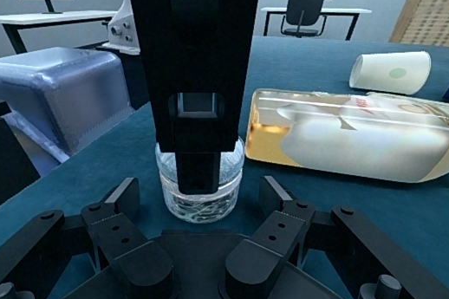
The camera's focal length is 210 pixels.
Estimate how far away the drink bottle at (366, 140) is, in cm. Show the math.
Real size: about 6.6 cm
Edges: (362, 176), (373, 97)
Size in the image = sqrt((373 - 362)^2 + (176 - 97)^2) = 80 px
Depth = focal length * real size / size in the image = 210 * 6.6 / 80 = 17.3 cm
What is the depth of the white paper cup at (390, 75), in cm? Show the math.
Real size: about 5.8 cm
Edges: (390, 53), (390, 91)
Size in the image = 91 - 53 = 38 px
Depth = focal length * real size / size in the image = 210 * 5.8 / 38 = 32.1 cm
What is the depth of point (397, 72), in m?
0.313
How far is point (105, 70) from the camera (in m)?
0.439
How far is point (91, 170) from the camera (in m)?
0.189
